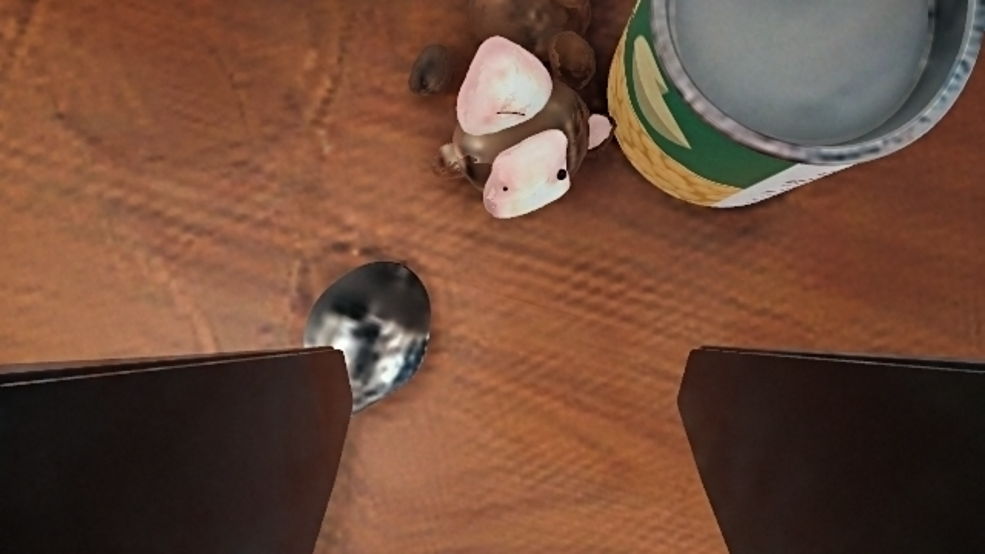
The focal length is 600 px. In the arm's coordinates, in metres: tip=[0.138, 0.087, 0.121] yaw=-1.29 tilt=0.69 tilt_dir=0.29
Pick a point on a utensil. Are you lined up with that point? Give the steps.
Utensil: at (382, 351)
Going straight down, the gripper lands at: (509, 339)
Gap right in the picture ≈ -0.034 m
Gap up in the picture ≈ -0.002 m
Picture right, in the arm's axes = (cos(yaw), sin(yaw)) = (cos(-1.29), sin(-1.29)) = (0.277, -0.961)
Picture up, in the arm's axes = (-sin(yaw), cos(yaw)) = (0.961, 0.277)
Move = gap right × picture right + gap up × picture up = -0.034 × (0.277, -0.961) + (-0.002) × (0.961, 0.277) = (-0.011, 0.032) m
New position = tip + move = (0.138, 0.087) + (-0.011, 0.032) = (0.127, 0.119) m
Length of the move = √((-0.011)² + 0.032²) = 0.034 m
Lined up (within 0.02 m)? 0.034 ≥ 0.02, so no
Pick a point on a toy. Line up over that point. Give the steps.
Toy: at (550, 139)
Going straight down, the gripper lands at: (509, 339)
Gap right in the picture ≈ 0.009 m
Gap up in the picture ≈ 0.048 m
Picture right, in the arm's axes = (cos(yaw), sin(yaw)) = (cos(-1.29), sin(-1.29)) = (0.277, -0.961)
Picture up, in the arm's axes = (-sin(yaw), cos(yaw)) = (0.961, 0.277)
Move = gap right × picture right + gap up × picture up = 0.009 × (0.277, -0.961) + 0.048 × (0.961, 0.277) = (0.049, 0.005) m
New position = tip + move = (0.138, 0.087) + (0.049, 0.005) = (0.187, 0.092) m
Length of the move = √(0.049² + 0.005²) = 0.049 m
Lined up to begin with (within 0.02 m)? 0.049 ≥ 0.02, so no
